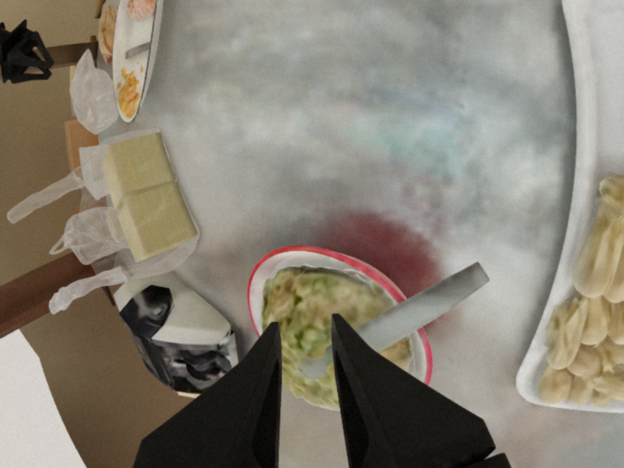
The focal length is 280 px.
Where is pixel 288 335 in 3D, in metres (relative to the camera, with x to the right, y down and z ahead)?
(-0.017, 0.070, 0.182)

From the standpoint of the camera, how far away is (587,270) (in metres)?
0.099

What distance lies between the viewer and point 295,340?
0.594ft

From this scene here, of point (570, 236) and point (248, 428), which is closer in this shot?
point (248, 428)

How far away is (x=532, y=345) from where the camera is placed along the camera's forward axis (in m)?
0.143

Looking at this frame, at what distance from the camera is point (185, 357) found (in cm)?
40.3

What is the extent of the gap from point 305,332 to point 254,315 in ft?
0.327

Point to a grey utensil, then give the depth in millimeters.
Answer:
(439, 292), 130 millimeters

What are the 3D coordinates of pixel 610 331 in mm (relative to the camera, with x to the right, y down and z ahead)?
(201, 65, 100)

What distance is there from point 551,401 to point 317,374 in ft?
0.624

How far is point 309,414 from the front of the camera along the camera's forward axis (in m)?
0.274

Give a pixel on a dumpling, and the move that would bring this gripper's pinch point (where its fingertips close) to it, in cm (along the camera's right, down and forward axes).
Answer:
(597,275), offset (16.0, -1.7, -1.7)

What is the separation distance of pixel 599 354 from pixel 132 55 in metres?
0.659

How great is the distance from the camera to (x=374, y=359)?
67 mm

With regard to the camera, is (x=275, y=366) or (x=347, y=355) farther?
(x=275, y=366)

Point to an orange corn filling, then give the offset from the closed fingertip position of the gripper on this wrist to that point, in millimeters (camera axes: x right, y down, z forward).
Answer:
[130, 106], offset (-289, -244, 237)

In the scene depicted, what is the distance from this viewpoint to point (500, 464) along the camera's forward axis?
28 mm

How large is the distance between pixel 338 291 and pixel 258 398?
12.3 centimetres

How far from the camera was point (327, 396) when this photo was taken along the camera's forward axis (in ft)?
0.594

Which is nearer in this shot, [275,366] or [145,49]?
[275,366]
